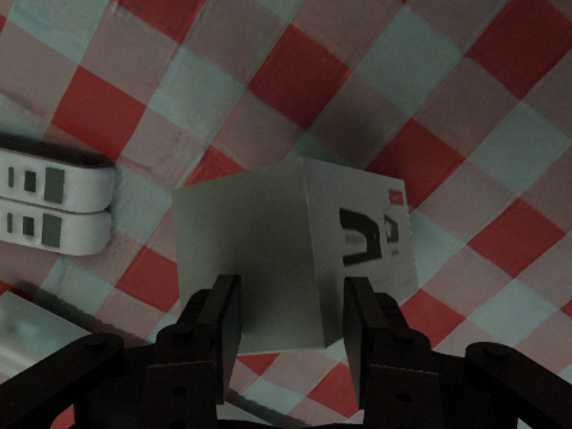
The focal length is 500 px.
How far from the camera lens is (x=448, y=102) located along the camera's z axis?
0.852 ft

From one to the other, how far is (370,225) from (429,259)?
0.119 metres

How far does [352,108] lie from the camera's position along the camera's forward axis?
0.261m

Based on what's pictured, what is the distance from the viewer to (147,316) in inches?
13.22

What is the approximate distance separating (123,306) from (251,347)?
195 millimetres

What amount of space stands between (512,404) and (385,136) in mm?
189

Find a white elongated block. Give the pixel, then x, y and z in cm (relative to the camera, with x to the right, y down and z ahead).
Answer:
(11,178), at (-15.1, -2.0, 26.6)

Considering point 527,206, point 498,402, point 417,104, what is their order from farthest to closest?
1. point 527,206
2. point 417,104
3. point 498,402

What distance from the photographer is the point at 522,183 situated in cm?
28.1

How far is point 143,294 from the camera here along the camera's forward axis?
1.072 ft

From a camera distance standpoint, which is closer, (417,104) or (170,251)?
(417,104)

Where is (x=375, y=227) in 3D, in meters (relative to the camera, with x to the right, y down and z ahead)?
(0.037, 0.005, 0.210)

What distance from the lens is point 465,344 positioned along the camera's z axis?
340 millimetres

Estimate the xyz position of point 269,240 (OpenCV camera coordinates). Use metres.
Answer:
(-0.005, 0.008, 0.159)

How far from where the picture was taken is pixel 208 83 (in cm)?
25.4

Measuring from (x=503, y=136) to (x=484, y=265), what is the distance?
8.3 centimetres

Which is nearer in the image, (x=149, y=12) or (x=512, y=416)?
(x=512, y=416)

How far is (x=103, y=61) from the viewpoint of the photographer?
0.820 ft
